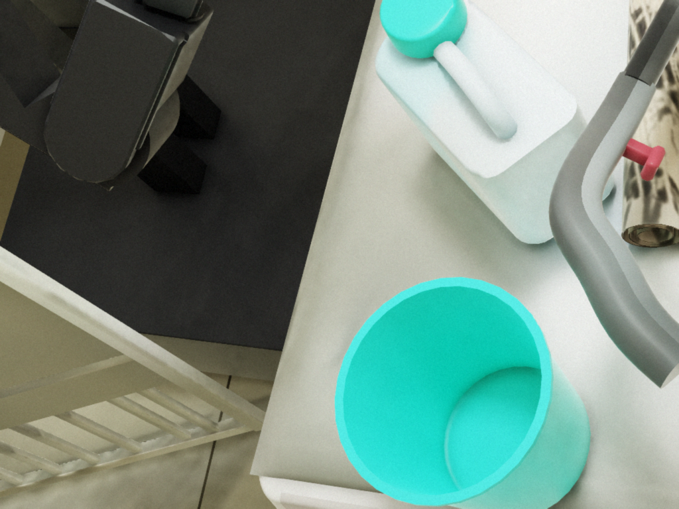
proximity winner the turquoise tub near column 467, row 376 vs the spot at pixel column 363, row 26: the turquoise tub near column 467, row 376
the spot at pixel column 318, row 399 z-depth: 46.4 inches
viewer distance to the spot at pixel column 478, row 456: 42.7 inches
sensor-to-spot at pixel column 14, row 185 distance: 101.7 inches
